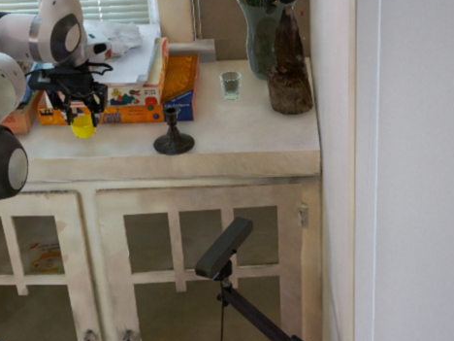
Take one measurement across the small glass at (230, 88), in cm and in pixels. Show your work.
Physical span ≈ 7.5 cm
Endpoints: (230, 71), (230, 100)
Span in the image = 100 − 71 = 29 px
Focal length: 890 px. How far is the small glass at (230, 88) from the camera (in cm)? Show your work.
Distance = focal length × physical span / span in the image = 890 × 7.5 / 29 = 230.2 cm
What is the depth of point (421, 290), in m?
1.008
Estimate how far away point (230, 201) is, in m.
2.078
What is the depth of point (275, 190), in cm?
206.6
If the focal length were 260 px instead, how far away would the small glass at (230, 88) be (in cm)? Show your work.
Distance = focal length × physical span / span in the image = 260 × 7.5 / 29 = 67.2 cm
